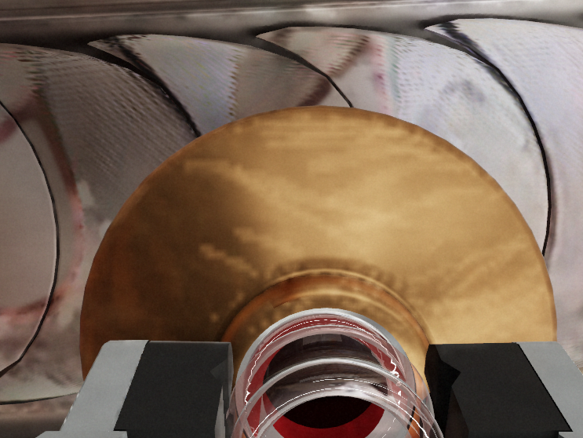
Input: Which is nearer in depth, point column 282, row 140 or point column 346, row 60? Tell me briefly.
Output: Point column 282, row 140 is the nearer one.
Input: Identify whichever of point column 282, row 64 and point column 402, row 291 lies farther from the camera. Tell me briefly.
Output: point column 282, row 64
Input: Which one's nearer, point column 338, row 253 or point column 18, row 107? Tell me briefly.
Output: point column 338, row 253
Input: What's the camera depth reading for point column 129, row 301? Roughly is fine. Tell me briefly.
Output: It's roughly 9 cm from the lens.
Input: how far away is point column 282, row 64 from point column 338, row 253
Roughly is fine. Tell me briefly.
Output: It's about 20 cm.
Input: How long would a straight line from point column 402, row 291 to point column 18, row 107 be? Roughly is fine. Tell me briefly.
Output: 24 cm
